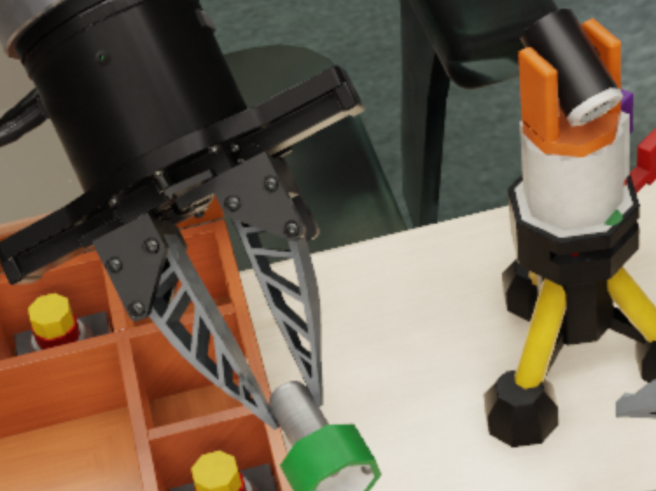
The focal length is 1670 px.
Distance from camera to the green octagonal socket located at (340, 467): does it exceed 1000 mm?
A) Yes
B) No
B) No
Say the depth of the stand located at (564, 275).
A) 749 mm
B) 2651 mm
C) 1409 mm
A) 749 mm
Need the farther of the spot at pixel (338, 203) and the forked cylinder located at (586, 124) from the camera.
A) the spot at pixel (338, 203)
B) the forked cylinder located at (586, 124)
A) the spot at pixel (338, 203)
Tell me the distance from the camera to the yellow octagonal block located at (212, 467).
A) 747 mm
B) 1642 mm
C) 339 mm
A) 747 mm
From where the camera stands, is the spot at pixel (287, 336) or the spot at pixel (532, 208) closer?
A) the spot at pixel (287, 336)
B) the spot at pixel (532, 208)
A) the spot at pixel (287, 336)
